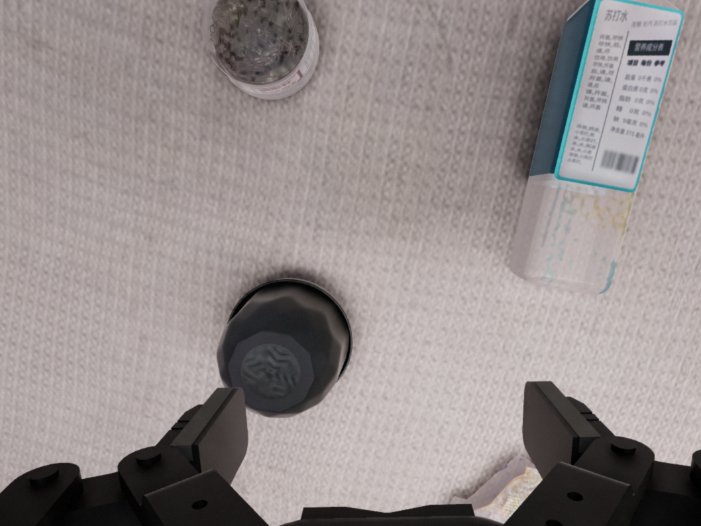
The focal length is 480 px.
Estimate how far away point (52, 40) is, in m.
0.290
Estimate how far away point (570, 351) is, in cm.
33.6
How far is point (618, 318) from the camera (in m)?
0.330
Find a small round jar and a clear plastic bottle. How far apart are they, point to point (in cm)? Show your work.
Small round jar: pixel (240, 26), depth ~ 25.7 cm
Clear plastic bottle: pixel (586, 239), depth ~ 26.7 cm
Offset in the image plane ~ 21.8 cm
Depth offset = 26.7 - 25.7 = 1.0 cm
Distance = sqrt(offset in the image plane**2 + depth offset**2) = sqrt(21.8**2 + 1.0**2) = 21.8 cm
